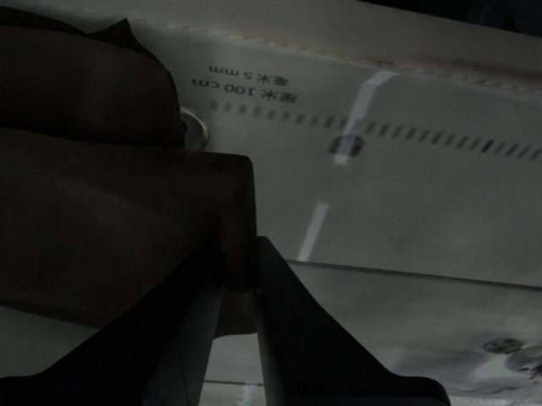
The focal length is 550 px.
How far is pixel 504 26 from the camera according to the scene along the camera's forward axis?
1.025m

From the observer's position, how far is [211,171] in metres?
0.144

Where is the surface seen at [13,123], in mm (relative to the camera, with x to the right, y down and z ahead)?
(-69, -21, 147)

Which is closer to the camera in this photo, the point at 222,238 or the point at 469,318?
the point at 222,238

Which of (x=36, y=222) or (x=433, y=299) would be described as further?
(x=433, y=299)

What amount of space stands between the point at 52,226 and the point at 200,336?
64 millimetres

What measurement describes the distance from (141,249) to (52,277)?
41mm

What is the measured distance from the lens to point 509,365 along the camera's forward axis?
1.225ft

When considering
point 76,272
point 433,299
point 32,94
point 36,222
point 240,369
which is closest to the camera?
point 32,94

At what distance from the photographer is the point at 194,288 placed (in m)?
0.127

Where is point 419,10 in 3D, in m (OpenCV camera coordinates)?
(0.269, -0.349, 0.996)

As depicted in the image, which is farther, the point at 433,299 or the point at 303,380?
the point at 433,299

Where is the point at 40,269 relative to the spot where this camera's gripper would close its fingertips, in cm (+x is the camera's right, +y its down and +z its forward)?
(-7.0, 1.0, 2.3)

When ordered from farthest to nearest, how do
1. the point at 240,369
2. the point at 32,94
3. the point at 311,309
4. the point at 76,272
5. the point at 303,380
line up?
1. the point at 240,369
2. the point at 76,272
3. the point at 32,94
4. the point at 311,309
5. the point at 303,380

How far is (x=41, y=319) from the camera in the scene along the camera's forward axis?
253 mm

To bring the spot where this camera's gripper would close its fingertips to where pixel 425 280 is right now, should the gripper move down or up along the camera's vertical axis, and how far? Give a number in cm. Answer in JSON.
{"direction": "down", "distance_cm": 2.6}

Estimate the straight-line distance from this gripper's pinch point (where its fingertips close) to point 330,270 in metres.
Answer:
0.113

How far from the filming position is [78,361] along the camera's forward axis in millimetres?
99

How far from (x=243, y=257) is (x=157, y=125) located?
4.3cm

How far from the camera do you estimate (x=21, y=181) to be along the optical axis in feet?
0.488

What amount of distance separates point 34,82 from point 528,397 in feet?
1.421

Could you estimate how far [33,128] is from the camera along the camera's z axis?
0.491ft

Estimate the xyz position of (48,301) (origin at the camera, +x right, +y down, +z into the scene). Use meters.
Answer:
(-0.082, 0.036, 0.203)

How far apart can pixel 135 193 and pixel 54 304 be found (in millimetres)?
83

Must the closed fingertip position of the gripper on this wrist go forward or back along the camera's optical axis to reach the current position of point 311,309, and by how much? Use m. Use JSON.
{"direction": "back", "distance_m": 0.045}

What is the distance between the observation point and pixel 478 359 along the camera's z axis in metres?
0.363

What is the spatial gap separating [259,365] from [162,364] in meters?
0.280
